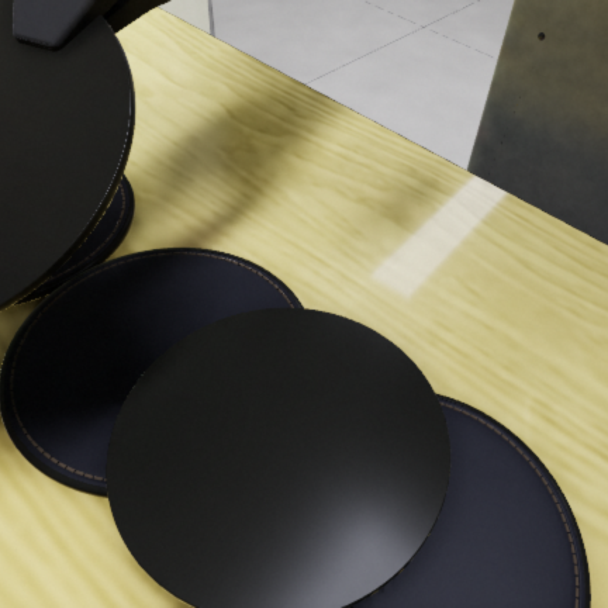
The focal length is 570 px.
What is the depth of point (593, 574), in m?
0.182
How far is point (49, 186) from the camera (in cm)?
14.5
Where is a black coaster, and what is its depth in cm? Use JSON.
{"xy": [238, 431], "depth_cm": 19.2}
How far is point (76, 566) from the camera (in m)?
0.168
